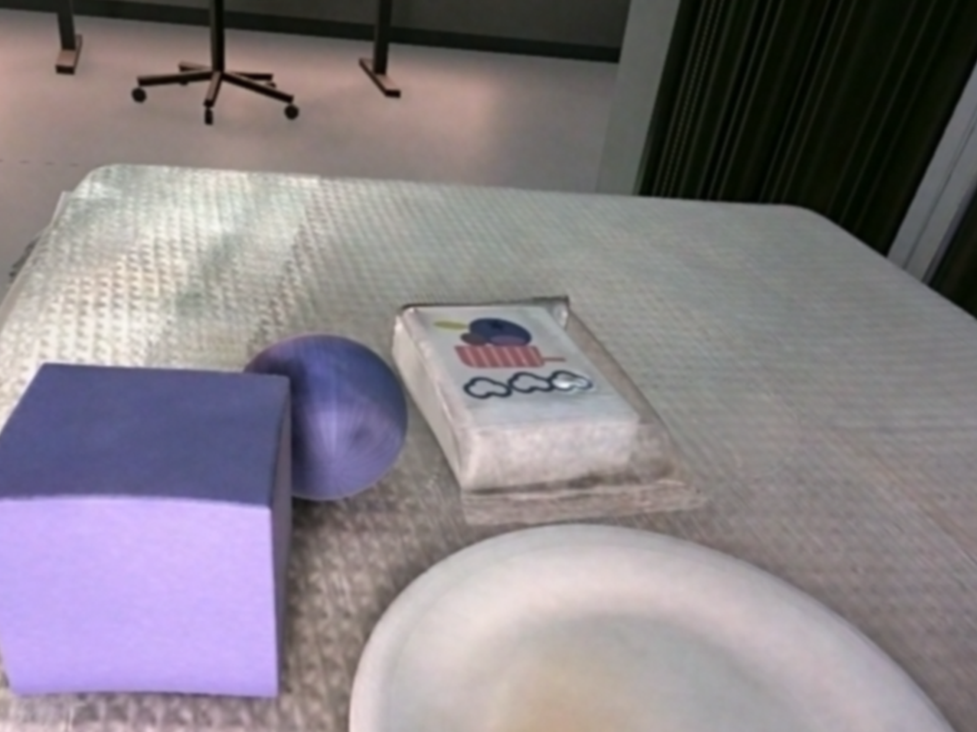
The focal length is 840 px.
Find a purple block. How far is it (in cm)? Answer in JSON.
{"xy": [159, 505], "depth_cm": 19.4}
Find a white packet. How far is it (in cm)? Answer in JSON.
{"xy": [592, 453], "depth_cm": 31.7}
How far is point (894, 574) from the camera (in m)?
0.32
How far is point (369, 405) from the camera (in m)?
0.28
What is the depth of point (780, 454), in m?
0.38
